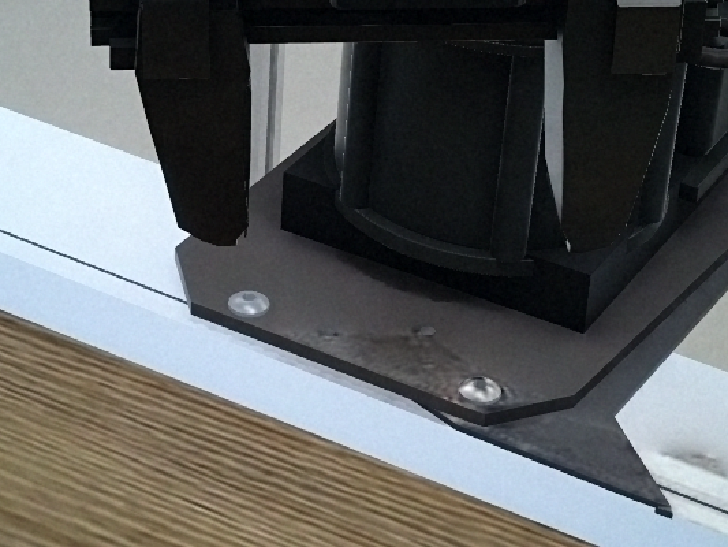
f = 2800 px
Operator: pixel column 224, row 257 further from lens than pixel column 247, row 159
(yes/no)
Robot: yes
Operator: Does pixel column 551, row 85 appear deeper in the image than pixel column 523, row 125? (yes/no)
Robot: no
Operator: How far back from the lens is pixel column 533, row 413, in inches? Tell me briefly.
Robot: Estimated at 26.1 inches.
